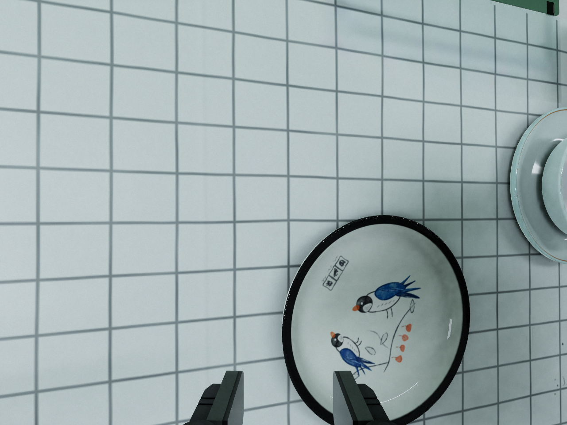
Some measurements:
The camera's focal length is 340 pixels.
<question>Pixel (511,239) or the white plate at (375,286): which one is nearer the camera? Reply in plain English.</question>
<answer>The white plate at (375,286) is closest.</answer>
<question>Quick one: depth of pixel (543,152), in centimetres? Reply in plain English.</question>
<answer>38.1 cm or so.</answer>
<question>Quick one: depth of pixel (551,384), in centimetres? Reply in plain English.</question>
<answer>39.0 cm or so.</answer>
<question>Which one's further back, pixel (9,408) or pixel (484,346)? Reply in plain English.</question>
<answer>That would be pixel (484,346).</answer>
